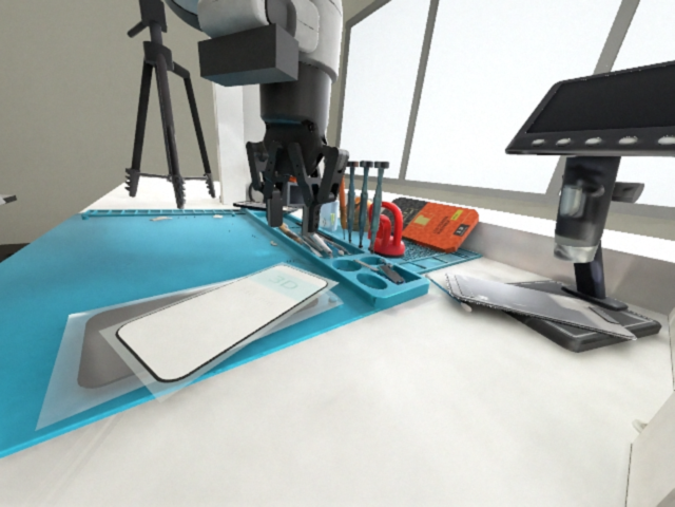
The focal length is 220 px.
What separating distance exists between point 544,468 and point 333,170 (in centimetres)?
24.5

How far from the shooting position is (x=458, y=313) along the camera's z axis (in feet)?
0.71

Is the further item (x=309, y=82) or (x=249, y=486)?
(x=309, y=82)

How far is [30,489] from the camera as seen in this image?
0.08 metres

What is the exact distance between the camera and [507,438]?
11.2 centimetres

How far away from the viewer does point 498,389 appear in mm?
139

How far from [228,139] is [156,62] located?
0.20m

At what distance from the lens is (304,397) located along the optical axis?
0.12m

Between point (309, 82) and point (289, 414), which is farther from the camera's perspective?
point (309, 82)

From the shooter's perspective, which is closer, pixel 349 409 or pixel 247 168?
pixel 349 409

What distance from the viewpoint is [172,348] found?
12.7 cm

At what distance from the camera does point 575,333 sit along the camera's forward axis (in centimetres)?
18.7

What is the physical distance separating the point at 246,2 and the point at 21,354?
255 mm

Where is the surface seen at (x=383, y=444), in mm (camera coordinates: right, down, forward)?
(21, 88, 104)

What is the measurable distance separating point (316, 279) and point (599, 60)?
1663 mm

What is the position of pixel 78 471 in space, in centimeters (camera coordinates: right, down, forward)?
(-9.7, 8.2, 8.4)

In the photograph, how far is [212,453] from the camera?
0.308ft
